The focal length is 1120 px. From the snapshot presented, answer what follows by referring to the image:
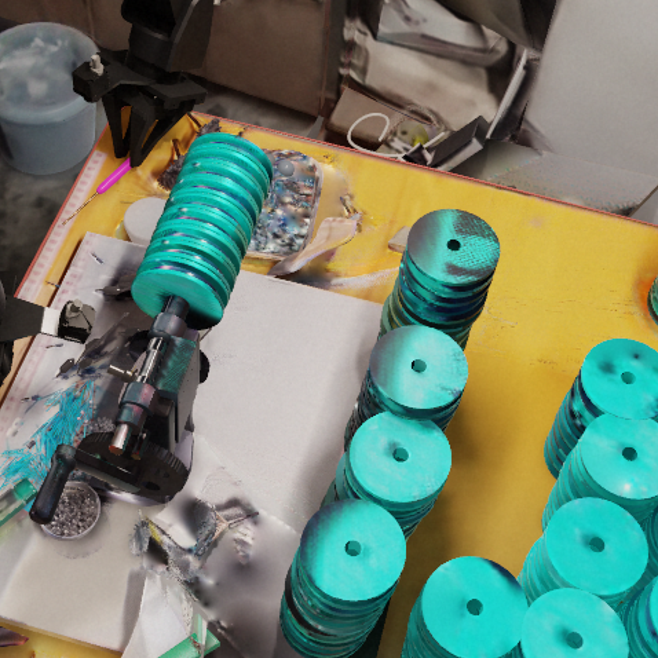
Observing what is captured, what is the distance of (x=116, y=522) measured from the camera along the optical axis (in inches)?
37.37

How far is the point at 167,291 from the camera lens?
2.846 feet

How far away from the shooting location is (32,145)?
191.5 centimetres

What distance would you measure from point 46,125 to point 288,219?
89.4 centimetres

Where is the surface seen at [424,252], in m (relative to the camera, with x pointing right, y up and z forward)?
(0.076, 0.060, 0.890)

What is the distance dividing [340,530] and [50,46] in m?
1.434

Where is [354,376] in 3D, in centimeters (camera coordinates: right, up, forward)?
(2.4, -4.4, 103.8)

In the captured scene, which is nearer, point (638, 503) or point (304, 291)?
point (638, 503)

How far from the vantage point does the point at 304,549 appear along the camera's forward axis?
0.787m

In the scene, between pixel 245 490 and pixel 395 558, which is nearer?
pixel 395 558

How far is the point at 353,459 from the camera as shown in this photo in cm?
82.8

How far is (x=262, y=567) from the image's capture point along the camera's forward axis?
934 millimetres

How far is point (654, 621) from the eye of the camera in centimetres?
79.3

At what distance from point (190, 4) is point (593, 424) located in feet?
1.774

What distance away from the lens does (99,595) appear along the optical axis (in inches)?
36.00

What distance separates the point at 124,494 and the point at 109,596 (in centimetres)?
8.7

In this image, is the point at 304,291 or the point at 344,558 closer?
the point at 344,558

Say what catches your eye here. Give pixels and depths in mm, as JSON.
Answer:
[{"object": "winding machine", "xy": [209, 252], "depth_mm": 864}]
